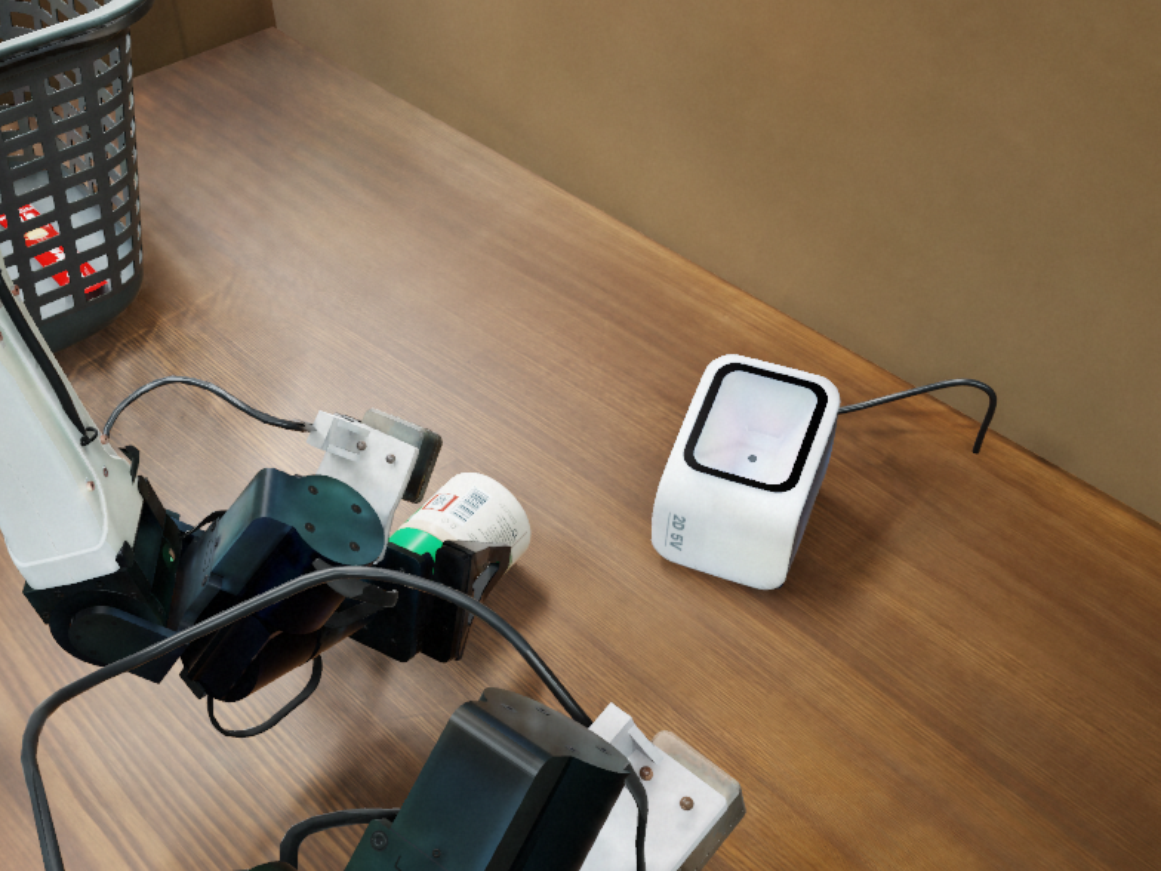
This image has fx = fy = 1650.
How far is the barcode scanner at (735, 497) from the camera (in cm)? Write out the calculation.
True size ≈ 14.0 cm
Edges: (710, 574), (780, 366)
Size in pixels = √((780 − 710)² + (574 − 366)²) = 219 px
Distance from the camera = focal length × true size / size in pixels = 1650 × 14.0 / 219 = 105.5 cm
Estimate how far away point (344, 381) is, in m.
1.201
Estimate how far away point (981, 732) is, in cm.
93.3
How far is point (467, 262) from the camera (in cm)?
130.4
